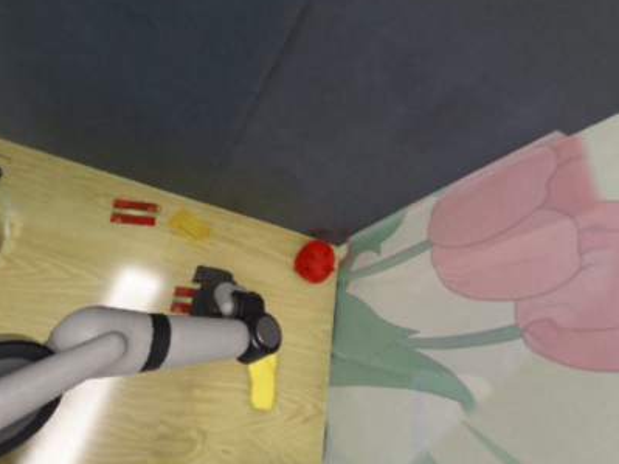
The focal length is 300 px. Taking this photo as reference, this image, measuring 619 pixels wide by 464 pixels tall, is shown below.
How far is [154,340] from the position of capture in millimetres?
325

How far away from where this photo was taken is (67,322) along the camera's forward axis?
28.2cm

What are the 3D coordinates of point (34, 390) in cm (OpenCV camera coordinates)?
(-22.5, 12.3, 23.0)

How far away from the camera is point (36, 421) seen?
248 mm

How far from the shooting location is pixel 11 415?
219mm

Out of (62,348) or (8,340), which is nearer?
(8,340)

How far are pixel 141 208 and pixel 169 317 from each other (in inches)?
15.97

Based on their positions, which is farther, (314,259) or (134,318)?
(314,259)

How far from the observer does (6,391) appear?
8.60 inches

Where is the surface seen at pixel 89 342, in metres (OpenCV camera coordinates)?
(-0.216, 0.101, 0.272)

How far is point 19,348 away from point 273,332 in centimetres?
28.7

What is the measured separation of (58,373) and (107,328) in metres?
0.053

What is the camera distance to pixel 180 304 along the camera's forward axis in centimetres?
64.6

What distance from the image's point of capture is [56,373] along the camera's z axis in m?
0.243

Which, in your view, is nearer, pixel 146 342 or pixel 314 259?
pixel 146 342

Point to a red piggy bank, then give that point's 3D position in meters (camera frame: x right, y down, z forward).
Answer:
(312, 259), at (-0.024, 0.066, 0.744)

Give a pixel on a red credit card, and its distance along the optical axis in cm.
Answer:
[124,210], 64.0 cm

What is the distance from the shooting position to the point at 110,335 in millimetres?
284

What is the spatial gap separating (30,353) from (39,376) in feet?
0.092
